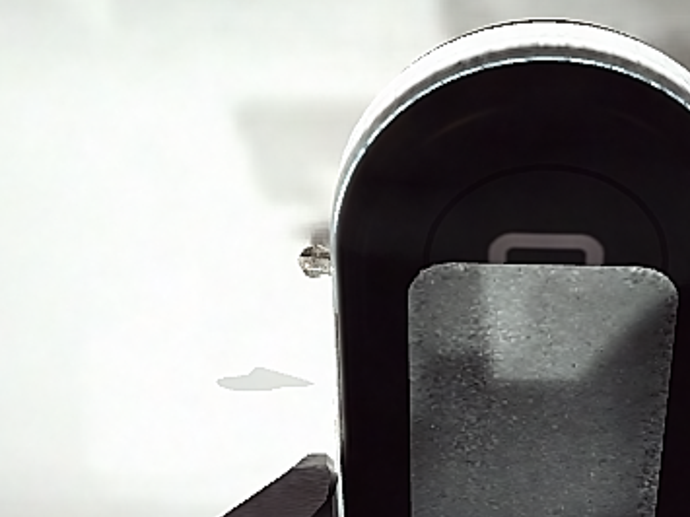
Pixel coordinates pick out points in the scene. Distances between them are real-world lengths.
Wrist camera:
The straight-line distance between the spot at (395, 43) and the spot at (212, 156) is 0.033 m.
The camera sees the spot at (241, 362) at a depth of 0.260 m.
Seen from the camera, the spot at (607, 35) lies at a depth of 0.131 m.
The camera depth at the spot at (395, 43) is 0.206 m.
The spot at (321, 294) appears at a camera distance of 0.245 m.
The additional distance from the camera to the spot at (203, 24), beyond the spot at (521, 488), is 0.057 m.
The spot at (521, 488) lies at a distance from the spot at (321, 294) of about 0.097 m.
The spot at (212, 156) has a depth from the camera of 0.226 m.
